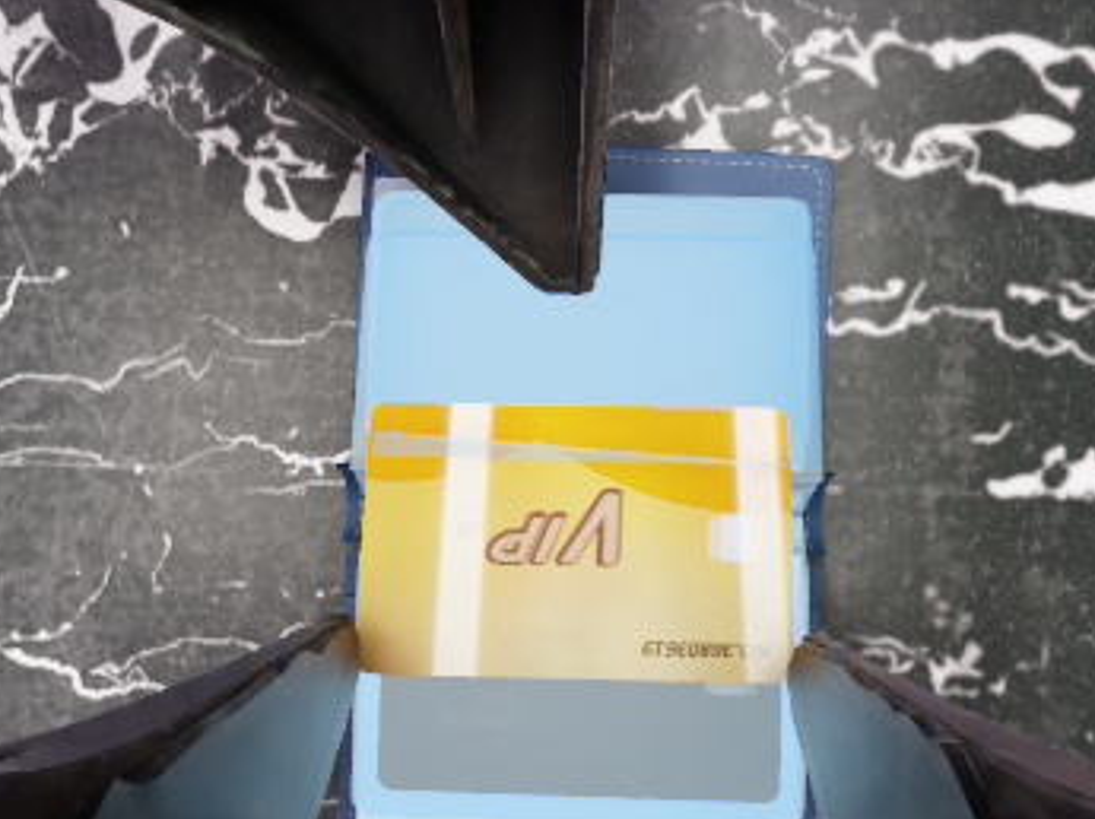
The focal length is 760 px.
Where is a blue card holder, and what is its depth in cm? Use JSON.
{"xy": [706, 325], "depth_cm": 15.8}
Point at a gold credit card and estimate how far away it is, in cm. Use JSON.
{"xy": [484, 560], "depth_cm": 15.0}
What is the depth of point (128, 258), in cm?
17.5
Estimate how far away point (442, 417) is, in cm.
15.5
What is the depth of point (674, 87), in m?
0.17
